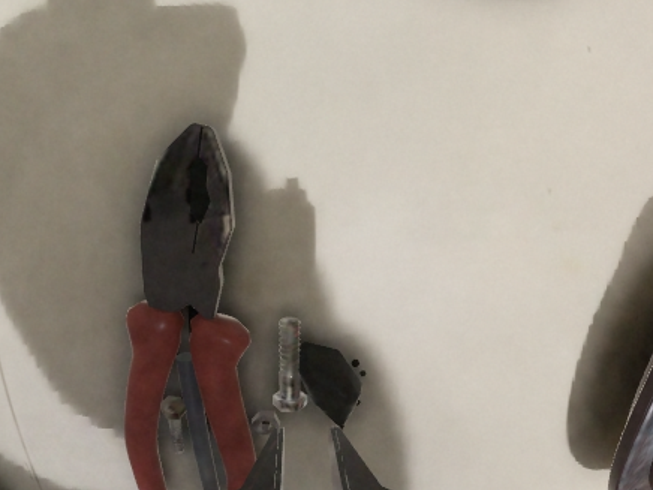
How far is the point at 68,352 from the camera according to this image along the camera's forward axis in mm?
136

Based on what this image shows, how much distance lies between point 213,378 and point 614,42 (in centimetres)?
24.2

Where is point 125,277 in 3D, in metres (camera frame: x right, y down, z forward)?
(-0.079, 0.012, 0.133)

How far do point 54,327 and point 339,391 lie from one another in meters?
0.127

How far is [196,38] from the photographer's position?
0.389 feet

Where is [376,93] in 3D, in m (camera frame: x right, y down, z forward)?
(0.019, -0.055, 0.129)

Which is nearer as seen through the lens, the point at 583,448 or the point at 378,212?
the point at 378,212

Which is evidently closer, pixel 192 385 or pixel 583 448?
pixel 192 385

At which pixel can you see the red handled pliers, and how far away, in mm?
(178, 250), 123 mm

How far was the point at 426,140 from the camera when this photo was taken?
0.134m

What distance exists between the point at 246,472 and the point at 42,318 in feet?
0.377

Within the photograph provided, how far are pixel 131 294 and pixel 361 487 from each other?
115 millimetres

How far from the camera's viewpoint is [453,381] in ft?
0.510

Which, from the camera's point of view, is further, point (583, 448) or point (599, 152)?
point (583, 448)

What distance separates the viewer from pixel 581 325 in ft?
0.519

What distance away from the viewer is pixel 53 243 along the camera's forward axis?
0.127m

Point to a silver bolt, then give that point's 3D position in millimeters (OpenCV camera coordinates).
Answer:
[291,360], at (-13, 43, 136)

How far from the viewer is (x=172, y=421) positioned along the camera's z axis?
0.443 ft

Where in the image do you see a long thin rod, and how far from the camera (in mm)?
[187,369], 133 mm

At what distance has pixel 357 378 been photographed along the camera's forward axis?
0.474ft
